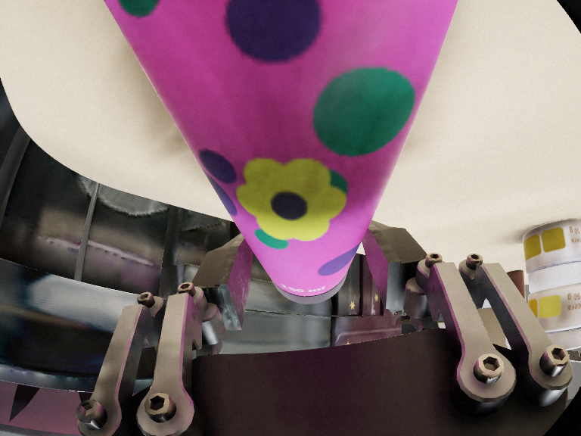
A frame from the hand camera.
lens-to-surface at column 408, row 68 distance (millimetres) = 47
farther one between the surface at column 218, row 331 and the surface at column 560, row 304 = surface at column 560, row 304
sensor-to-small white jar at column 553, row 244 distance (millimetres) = 142
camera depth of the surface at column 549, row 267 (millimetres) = 142
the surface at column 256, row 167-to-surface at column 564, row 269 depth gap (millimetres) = 62
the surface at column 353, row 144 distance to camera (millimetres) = 61
